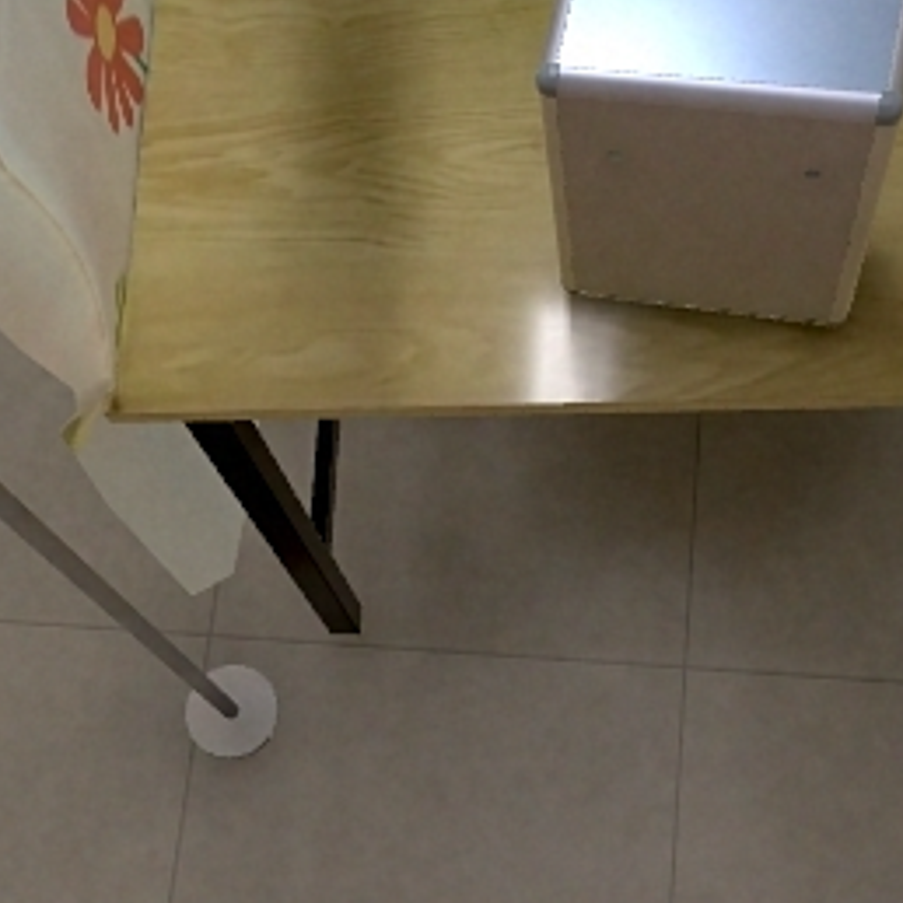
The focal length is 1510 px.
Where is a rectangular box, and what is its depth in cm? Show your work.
Position in the image: (775, 131)
Opposite edges: (542, 106), (892, 150)
Size in the image = √((892 - 542)² + (150 - 106)²) = 353 px
True size ≈ 20.8 cm
Depth = focal length × true size / size in the image = 1510 × 20.8 / 353 = 89.0 cm
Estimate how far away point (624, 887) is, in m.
1.765
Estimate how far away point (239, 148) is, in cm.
128.3
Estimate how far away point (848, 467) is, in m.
1.860
